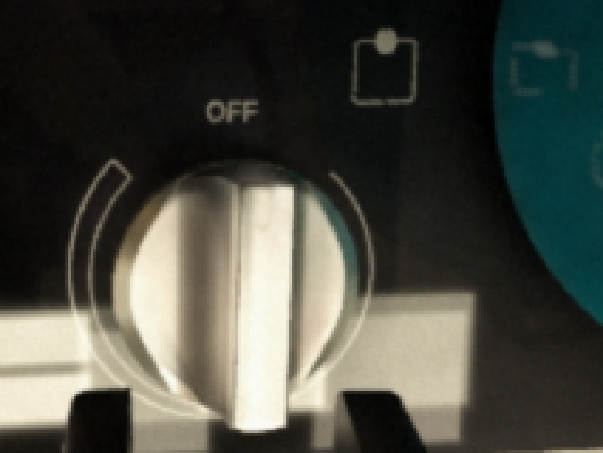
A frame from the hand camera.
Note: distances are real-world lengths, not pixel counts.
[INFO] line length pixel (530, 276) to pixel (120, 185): 3 inches
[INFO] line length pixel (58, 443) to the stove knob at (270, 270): 2 inches
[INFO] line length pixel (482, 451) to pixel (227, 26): 4 inches
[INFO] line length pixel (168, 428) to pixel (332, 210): 2 inches
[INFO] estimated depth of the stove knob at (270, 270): 8 inches
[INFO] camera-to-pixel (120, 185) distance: 8 inches
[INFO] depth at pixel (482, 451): 9 inches
